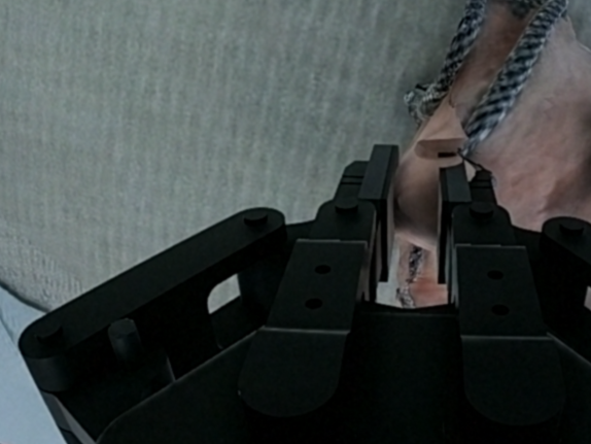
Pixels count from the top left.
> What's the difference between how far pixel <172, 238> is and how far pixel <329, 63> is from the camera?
Approximately 5.0 cm
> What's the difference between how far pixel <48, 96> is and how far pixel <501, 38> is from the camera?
Approximately 8.7 cm
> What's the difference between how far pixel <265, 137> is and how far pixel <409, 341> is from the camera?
Approximately 15.5 cm
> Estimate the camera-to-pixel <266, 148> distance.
Approximately 23.9 cm
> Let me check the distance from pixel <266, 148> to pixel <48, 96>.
Approximately 10.7 cm
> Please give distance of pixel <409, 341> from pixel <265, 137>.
Approximately 16.6 cm
